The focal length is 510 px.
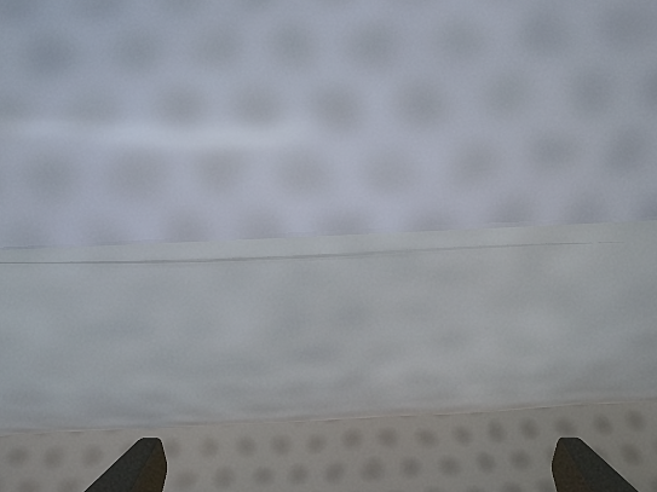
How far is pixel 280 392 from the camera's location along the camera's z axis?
0.086 metres

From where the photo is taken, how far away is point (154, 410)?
0.090 m

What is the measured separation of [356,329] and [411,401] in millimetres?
25

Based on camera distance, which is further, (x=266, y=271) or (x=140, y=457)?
(x=140, y=457)

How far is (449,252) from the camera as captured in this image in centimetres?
7.1

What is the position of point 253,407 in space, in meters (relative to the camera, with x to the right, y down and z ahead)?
(-0.013, 0.028, 0.090)

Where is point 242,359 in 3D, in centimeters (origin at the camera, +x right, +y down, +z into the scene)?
(-1.3, 1.7, 7.9)

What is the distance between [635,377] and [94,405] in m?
0.092

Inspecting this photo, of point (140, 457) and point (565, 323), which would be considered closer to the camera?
point (565, 323)

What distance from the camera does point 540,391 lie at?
9.0cm

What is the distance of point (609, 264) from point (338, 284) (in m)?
0.039

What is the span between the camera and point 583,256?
71mm

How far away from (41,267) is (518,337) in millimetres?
70

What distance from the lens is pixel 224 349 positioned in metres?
0.078

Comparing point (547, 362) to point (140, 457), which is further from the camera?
point (140, 457)

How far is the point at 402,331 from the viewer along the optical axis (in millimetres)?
78

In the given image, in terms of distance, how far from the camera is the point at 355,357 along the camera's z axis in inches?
3.17

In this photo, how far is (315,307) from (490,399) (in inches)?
1.64

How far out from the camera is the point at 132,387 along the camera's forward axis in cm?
8.3

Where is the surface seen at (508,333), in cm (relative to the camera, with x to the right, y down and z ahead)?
(2.8, 1.3, 7.8)
